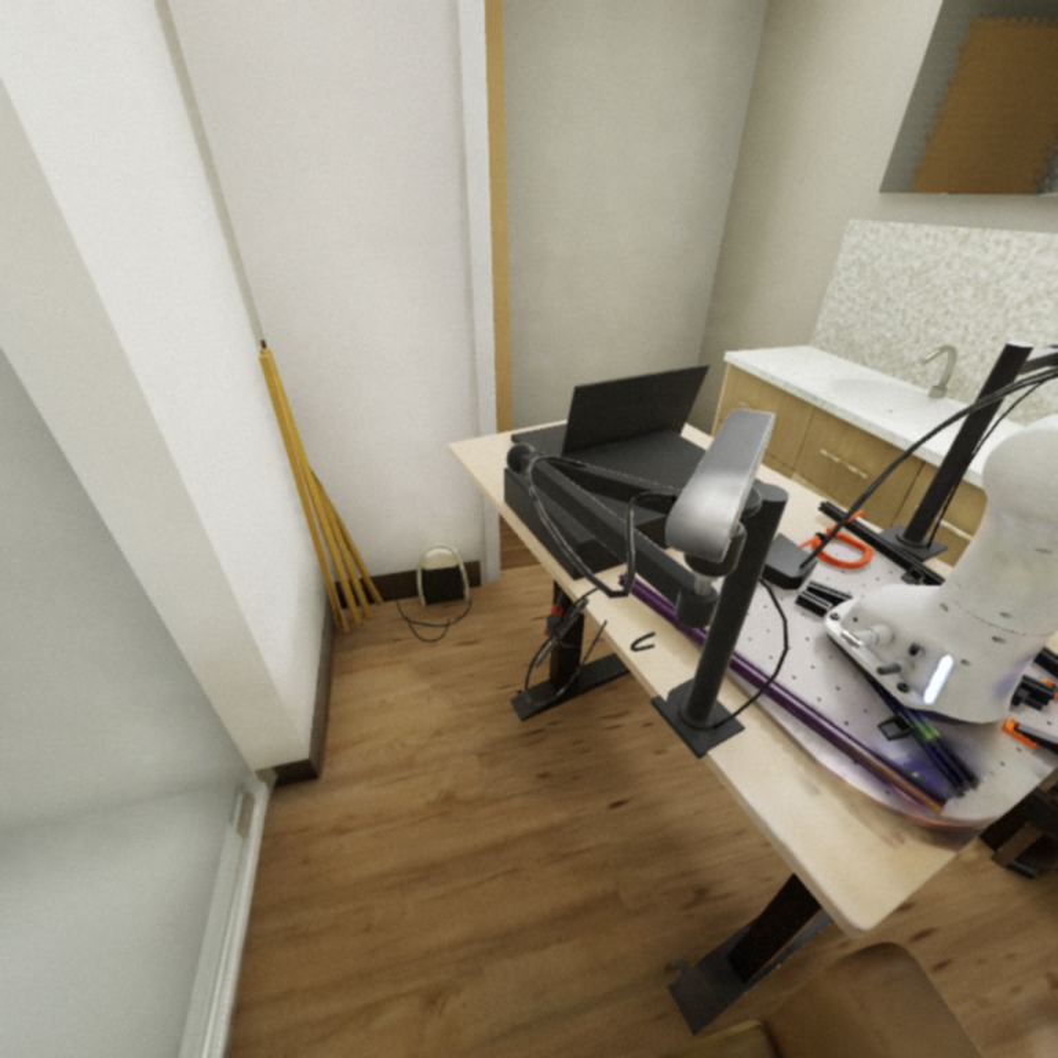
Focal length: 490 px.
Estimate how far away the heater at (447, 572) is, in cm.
183.0
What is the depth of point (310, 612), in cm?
158.4
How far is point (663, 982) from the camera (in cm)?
104.2
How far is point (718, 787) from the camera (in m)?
1.383
